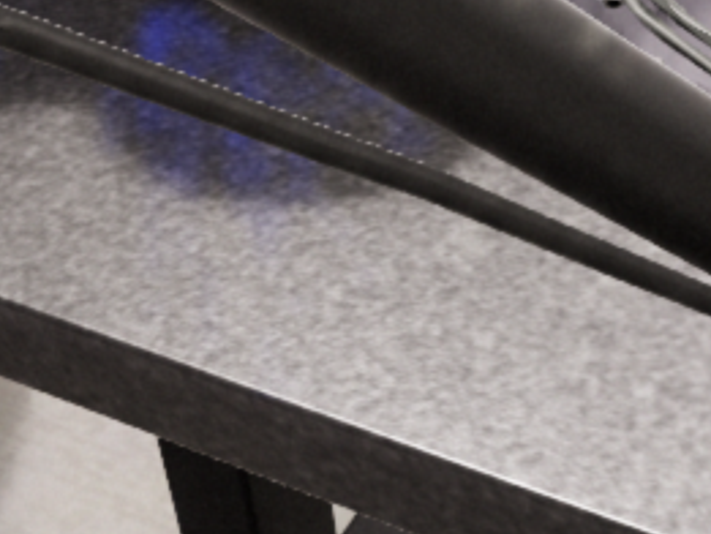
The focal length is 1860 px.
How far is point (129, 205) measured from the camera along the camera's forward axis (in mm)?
569

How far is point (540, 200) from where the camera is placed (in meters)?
0.556

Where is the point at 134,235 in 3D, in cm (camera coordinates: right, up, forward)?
(-6.5, 0.9, 55.9)

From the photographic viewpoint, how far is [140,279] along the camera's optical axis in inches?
21.47

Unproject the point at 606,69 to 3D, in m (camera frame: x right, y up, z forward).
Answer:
(0.033, 0.026, 0.245)

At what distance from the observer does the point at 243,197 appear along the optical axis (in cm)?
56.8

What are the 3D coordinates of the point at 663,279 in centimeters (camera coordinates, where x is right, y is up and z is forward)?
(4.4, -0.2, 26.3)

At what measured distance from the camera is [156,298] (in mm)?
539

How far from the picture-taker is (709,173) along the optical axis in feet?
0.851

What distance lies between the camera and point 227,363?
0.517m

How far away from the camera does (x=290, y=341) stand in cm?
52.1

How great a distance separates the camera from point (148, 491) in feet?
5.140
